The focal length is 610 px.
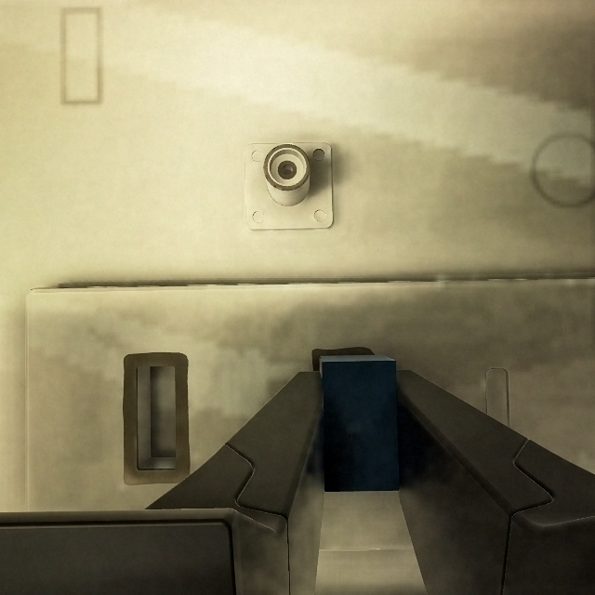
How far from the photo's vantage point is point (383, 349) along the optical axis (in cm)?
11.6

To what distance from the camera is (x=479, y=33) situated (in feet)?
0.416

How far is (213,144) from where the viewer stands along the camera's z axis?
0.414 feet

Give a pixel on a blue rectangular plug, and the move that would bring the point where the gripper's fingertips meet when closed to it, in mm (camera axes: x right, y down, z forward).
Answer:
(372, 444), offset (3, 5, -13)

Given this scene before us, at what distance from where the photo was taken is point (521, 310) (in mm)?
116

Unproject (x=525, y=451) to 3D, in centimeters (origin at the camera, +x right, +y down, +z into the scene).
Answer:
(2.7, 1.8, 7.3)

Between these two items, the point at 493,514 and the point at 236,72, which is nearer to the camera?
the point at 493,514

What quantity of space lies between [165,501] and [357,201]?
0.079 meters

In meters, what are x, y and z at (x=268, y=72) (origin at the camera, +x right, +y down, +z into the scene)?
(-0.006, -0.046, 0.127)

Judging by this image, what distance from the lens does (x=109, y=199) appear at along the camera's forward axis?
126 millimetres

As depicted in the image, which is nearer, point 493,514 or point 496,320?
point 493,514

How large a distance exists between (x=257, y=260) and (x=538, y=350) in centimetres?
5.7

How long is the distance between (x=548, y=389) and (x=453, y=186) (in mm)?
44

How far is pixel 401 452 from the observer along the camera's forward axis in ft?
0.316

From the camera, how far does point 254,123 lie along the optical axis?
0.126m

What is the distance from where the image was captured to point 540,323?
0.380ft

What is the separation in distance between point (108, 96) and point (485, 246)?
8.3 cm
